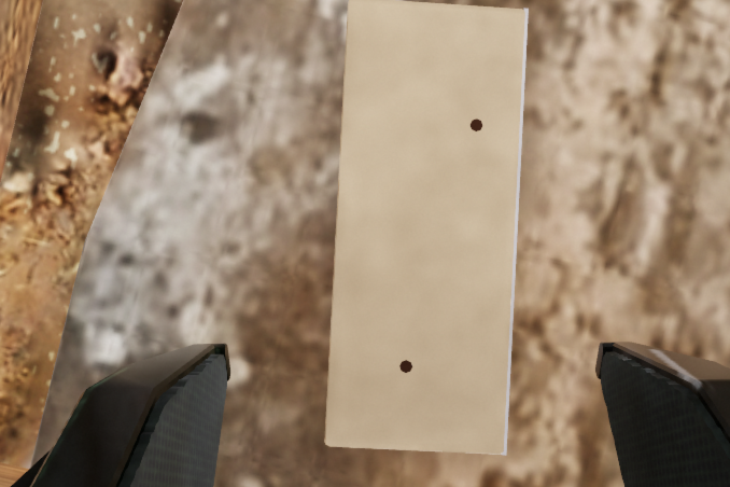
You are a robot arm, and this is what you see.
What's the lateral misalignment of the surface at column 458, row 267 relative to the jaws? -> Right 0.006 m
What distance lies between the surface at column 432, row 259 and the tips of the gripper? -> 0.017 m
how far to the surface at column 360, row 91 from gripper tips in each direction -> Left 0.008 m, up 0.034 m, forward 0.026 m
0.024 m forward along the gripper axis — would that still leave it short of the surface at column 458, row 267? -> No
